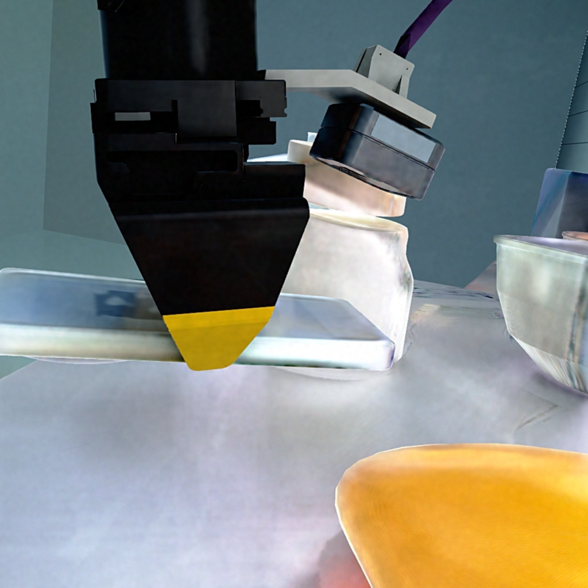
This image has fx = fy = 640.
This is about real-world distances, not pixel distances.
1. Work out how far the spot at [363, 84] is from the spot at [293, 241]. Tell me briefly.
They're about 7.1 centimetres apart.
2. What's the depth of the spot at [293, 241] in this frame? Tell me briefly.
The depth is 20.1 centimetres.
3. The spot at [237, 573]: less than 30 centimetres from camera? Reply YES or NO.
YES.
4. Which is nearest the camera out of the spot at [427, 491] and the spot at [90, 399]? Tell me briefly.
The spot at [427, 491] is in front.
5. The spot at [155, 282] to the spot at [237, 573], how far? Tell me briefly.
Best guess: 9.3 centimetres.
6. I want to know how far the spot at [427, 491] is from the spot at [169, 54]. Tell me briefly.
It's about 15.9 centimetres.
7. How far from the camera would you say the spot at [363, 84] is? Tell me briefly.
It's 23.0 centimetres away.
